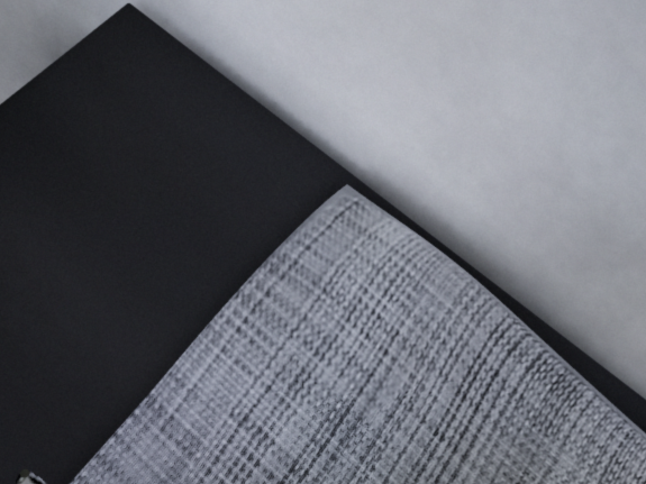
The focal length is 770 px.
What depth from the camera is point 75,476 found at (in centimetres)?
23.9

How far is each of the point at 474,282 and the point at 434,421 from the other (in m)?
0.058

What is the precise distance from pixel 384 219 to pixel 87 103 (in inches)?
4.96

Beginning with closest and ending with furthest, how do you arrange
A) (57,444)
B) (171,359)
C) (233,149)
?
(57,444)
(171,359)
(233,149)

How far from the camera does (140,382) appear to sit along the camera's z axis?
26.0cm

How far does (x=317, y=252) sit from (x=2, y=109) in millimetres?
132

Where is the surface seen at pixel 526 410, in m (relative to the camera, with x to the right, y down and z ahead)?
(0.076, 0.063, 0.294)

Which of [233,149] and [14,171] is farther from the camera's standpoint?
[233,149]

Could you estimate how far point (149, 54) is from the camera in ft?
1.035

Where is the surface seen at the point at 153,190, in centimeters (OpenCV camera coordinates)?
(-6.5, -2.0, 29.0)

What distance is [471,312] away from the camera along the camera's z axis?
0.303 meters

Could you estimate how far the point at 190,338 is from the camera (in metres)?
0.271

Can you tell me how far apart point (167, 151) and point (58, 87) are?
50 mm

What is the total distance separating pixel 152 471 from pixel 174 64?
0.537 feet

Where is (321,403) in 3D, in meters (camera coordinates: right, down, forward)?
(-0.001, 0.057, 0.272)

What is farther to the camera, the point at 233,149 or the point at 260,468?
the point at 233,149

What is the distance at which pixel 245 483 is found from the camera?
0.254 meters

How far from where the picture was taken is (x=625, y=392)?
0.313m

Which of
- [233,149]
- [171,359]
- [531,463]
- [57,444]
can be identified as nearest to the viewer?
[57,444]

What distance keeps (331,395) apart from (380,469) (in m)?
0.030

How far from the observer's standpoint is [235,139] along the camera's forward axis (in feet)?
1.017

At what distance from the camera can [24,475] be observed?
0.082 meters

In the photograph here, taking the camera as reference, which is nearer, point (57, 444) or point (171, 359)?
point (57, 444)
